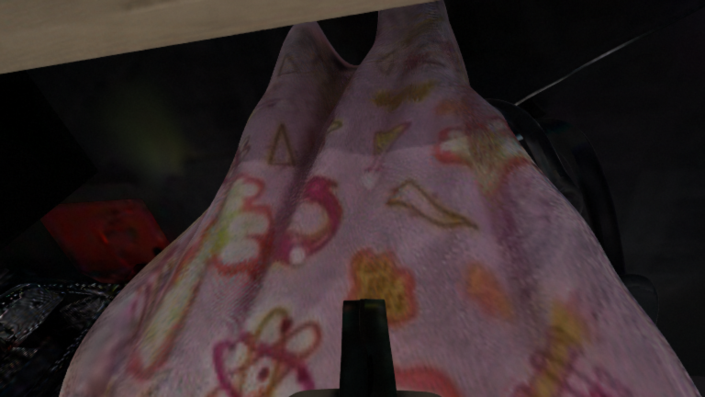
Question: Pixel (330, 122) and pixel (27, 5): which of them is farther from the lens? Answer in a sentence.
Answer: Pixel (330, 122) is further away.

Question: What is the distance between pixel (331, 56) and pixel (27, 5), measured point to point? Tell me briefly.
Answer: Just about 21.3 inches.

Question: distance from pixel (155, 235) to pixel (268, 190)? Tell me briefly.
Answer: Around 61.9 inches.

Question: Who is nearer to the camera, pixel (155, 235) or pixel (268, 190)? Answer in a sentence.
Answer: Pixel (268, 190) is closer to the camera.

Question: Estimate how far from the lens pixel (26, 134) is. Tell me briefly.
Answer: Roughly 49.7 inches.

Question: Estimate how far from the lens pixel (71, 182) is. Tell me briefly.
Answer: Estimated at 55.1 inches.

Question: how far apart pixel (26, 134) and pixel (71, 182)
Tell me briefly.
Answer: Looks like 8.3 inches.

